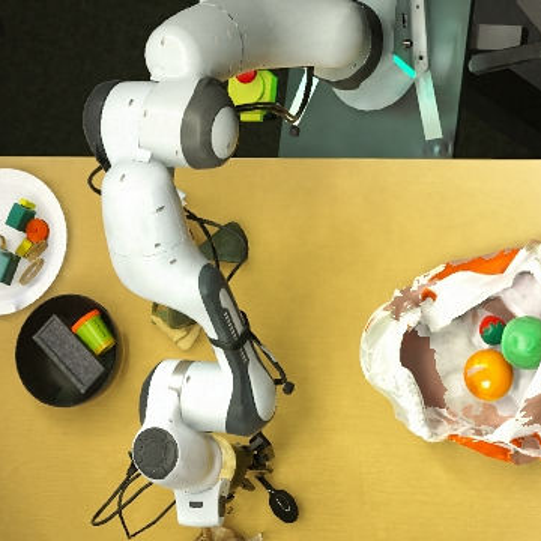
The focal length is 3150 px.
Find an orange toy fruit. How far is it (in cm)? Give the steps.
Pixel: (487, 383)
Endpoints: (470, 357), (507, 393)
Apparent size = √((507 - 470)² + (393 - 357)²) = 52 px
Physical size ≈ 7.3 cm
Distance from the camera = focal length × physical size / apparent size = 3150 × 7.3 / 52 = 442.2 cm
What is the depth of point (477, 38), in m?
4.735
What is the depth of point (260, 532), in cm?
459.1
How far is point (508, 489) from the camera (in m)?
4.471
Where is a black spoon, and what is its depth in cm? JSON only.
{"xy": [283, 501], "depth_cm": 458.5}
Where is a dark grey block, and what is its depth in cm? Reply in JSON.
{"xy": [57, 343], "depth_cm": 469.7}
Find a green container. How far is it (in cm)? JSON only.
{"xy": [101, 338], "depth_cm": 468.3}
